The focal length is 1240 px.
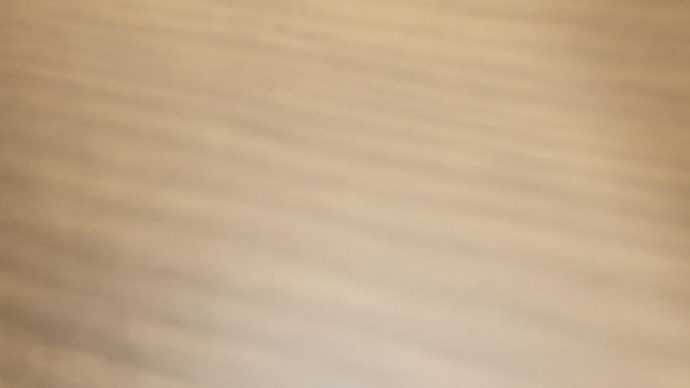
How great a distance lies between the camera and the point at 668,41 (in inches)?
7.08

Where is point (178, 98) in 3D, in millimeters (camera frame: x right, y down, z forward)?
(-28, -16, 205)

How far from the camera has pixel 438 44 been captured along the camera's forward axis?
0.626 ft

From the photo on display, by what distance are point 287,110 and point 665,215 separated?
6.1cm

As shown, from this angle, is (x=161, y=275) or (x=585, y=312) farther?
(x=161, y=275)

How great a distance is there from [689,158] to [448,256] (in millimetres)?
38

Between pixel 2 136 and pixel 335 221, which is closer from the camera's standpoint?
pixel 335 221

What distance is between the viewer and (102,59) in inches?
8.25

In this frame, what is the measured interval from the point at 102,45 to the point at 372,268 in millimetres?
61

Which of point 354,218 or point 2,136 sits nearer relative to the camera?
point 354,218

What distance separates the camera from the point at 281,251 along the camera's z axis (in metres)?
0.20

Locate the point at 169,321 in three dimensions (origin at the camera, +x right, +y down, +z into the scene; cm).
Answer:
(-2.9, 2.1, 20.5)

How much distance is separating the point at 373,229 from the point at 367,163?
0.034 ft

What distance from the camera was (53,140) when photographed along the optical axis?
21.2 centimetres

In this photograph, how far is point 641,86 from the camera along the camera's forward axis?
0.593ft

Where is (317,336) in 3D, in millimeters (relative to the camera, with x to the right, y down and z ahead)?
(-4, 23, 196)

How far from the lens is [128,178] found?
0.681ft

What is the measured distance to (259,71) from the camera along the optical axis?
20.0cm

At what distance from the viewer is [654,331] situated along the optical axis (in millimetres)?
179

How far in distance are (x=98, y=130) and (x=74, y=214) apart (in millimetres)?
15
